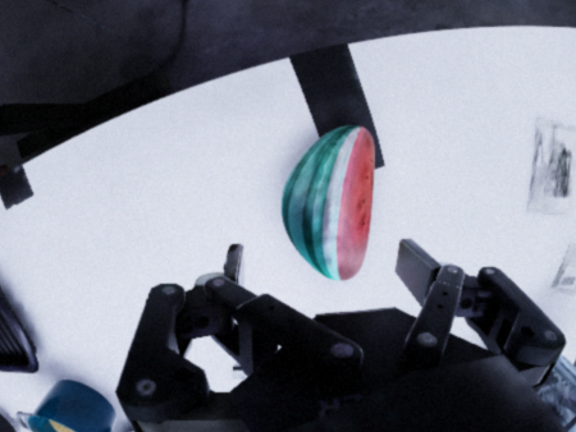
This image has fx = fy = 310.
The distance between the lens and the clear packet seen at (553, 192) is 0.299 meters.
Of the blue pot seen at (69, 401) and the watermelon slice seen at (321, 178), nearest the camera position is the watermelon slice.
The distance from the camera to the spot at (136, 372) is 0.066 meters.
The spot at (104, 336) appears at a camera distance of 0.288 meters.
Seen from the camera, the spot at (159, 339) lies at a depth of 0.080 meters.
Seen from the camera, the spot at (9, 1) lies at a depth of 0.652 meters.
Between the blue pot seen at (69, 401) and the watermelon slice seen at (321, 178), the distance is 0.395 meters.
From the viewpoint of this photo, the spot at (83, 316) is 0.277 meters away.
